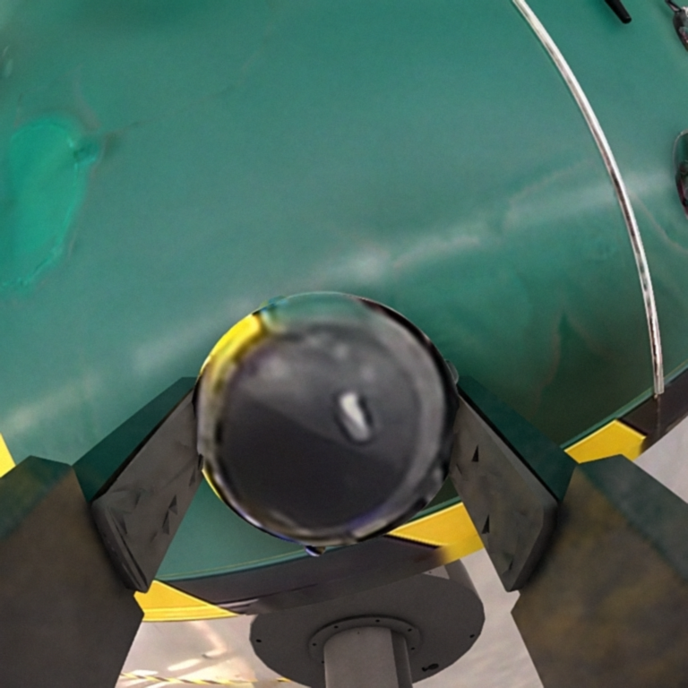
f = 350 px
Camera-wise, the dark grey watch case at [325, 443] or the point at [606, 580], which is closer?
The point at [606, 580]
What depth does the camera see the point at [662, 549] at?
About 0.015 meters
What's the camera depth reading for the point at [392, 342]?
About 0.055 meters
Which one is closer to the lens, the point at [387, 647] or the point at [312, 487], in this image?
The point at [312, 487]
So how far away from us is the point at [632, 221] in this picture?
About 0.072 meters
